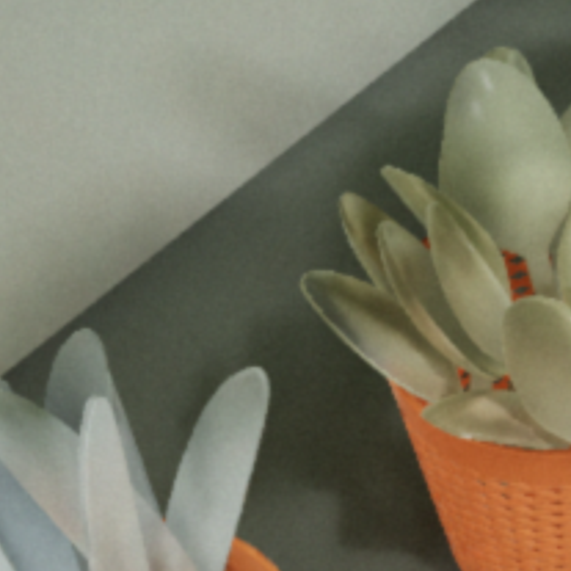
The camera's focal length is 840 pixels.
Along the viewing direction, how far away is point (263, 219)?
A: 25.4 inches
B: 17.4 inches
B
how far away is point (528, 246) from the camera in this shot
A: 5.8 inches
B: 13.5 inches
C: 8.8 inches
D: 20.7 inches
C
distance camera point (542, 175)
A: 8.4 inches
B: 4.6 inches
A
